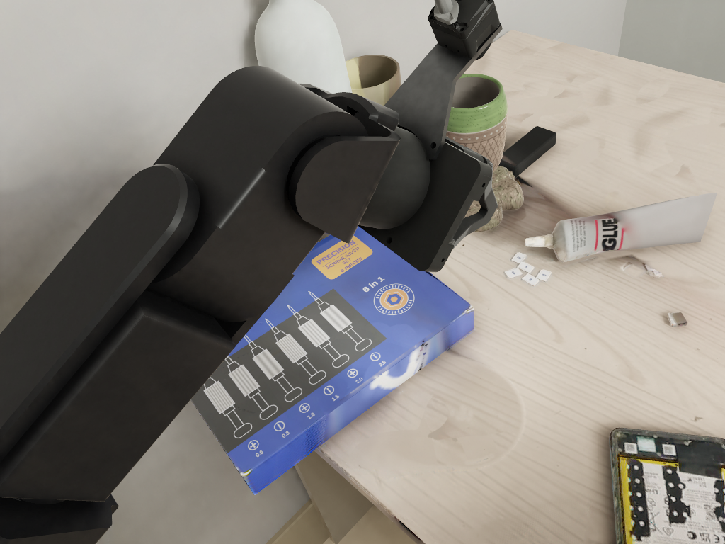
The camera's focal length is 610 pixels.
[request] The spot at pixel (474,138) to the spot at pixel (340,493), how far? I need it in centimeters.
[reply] 72.9
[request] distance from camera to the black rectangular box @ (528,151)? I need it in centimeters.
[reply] 62.6
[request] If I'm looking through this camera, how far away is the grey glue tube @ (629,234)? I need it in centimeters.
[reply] 50.8
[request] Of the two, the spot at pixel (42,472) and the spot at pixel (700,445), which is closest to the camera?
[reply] spot at pixel (42,472)
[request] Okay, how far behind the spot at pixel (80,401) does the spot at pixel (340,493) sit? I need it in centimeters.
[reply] 79.2
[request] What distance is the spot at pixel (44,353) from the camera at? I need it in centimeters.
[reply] 24.6
